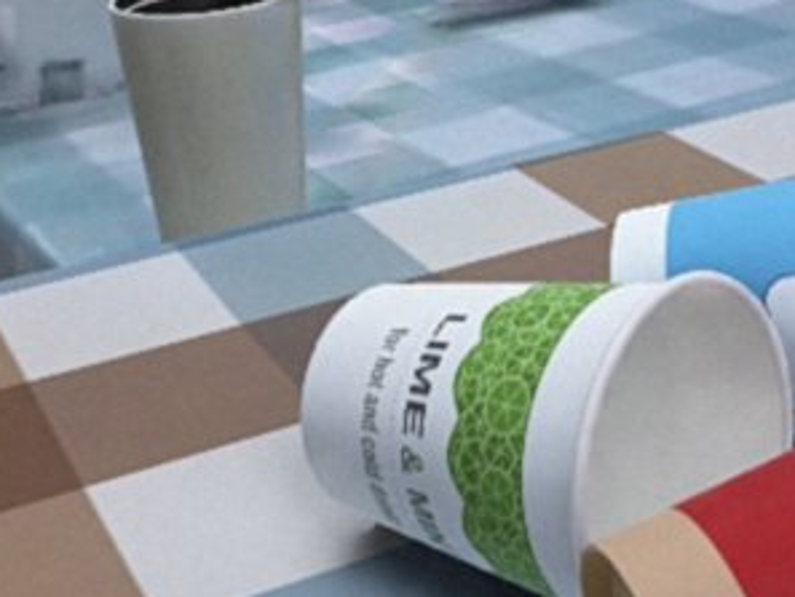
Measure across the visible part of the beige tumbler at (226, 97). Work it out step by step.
Physical size ~ 7.1 cm
Endpoints: (134, 118), (302, 80)
Size in the image = sqrt((302 - 134)**2 + (118 - 80)**2) = 172 px
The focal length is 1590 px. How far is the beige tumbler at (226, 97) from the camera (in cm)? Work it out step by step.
Distance from the camera = focal length * physical size / size in the image = 1590 * 7.1 / 172 = 65.6 cm
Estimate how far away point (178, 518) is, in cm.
36.1
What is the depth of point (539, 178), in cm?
55.2
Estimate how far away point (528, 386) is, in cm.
28.9
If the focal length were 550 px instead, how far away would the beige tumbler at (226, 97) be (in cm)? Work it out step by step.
Distance from the camera = focal length * physical size / size in the image = 550 * 7.1 / 172 = 22.7 cm
